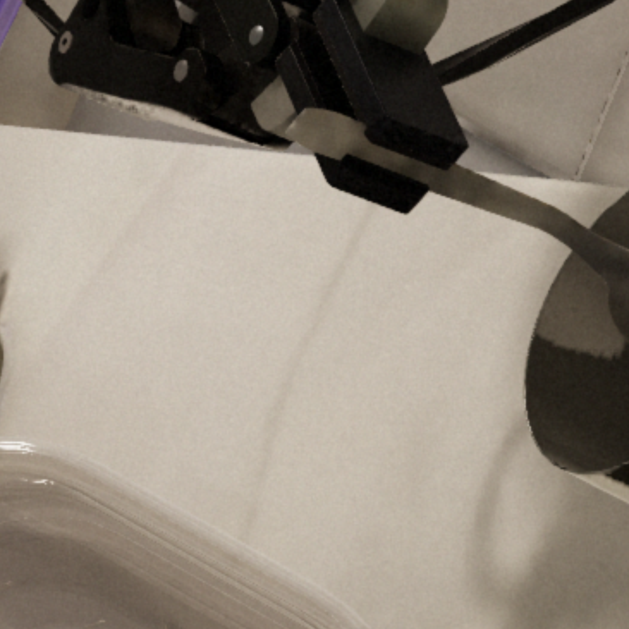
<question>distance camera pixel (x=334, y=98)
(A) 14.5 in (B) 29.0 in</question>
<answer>B</answer>
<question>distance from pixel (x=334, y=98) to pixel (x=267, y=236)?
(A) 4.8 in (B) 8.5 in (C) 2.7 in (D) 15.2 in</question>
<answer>D</answer>
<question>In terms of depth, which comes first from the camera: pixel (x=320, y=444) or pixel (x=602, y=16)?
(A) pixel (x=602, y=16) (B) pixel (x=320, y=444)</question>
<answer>B</answer>
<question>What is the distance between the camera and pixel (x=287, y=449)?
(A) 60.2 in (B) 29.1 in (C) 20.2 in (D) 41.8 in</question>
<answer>D</answer>
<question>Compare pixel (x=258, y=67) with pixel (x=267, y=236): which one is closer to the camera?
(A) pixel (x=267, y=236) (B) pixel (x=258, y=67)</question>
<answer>B</answer>
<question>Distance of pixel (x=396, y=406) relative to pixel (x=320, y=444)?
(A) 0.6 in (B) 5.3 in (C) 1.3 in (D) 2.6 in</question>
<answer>C</answer>
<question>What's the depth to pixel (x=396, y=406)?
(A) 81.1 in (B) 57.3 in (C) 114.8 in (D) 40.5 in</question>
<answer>D</answer>
